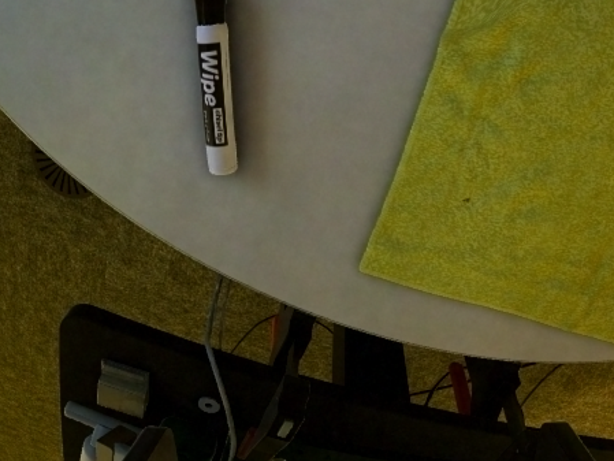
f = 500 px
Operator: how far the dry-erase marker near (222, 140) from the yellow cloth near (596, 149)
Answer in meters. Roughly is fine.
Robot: 0.24
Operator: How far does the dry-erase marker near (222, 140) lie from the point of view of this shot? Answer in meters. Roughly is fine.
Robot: 0.30
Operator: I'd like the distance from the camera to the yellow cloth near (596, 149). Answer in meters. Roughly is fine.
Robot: 0.29
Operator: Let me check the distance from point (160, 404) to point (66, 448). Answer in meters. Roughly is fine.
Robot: 0.17
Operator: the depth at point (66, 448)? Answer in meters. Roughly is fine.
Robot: 0.48
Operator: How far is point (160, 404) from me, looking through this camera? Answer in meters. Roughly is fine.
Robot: 0.42
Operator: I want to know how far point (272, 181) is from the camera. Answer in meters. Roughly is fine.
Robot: 0.33
